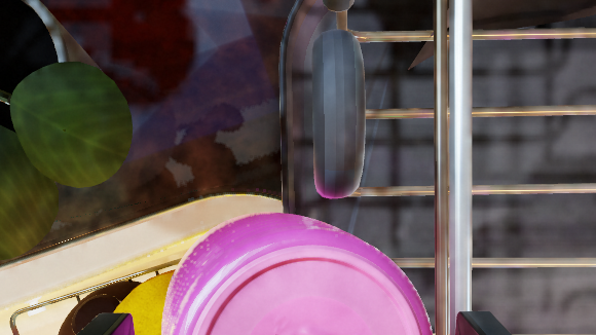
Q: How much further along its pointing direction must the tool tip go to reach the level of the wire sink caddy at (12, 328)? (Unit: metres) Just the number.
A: 0.181
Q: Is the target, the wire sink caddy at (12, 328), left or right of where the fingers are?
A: left
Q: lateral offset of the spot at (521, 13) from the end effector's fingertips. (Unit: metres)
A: 0.093 right
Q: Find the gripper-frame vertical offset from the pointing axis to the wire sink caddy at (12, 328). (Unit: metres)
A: 0.086 down
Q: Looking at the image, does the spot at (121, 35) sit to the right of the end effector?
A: Nope.
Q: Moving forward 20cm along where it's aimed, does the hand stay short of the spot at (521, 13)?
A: Nope.
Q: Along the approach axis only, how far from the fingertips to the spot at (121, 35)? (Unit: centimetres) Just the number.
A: 13.8
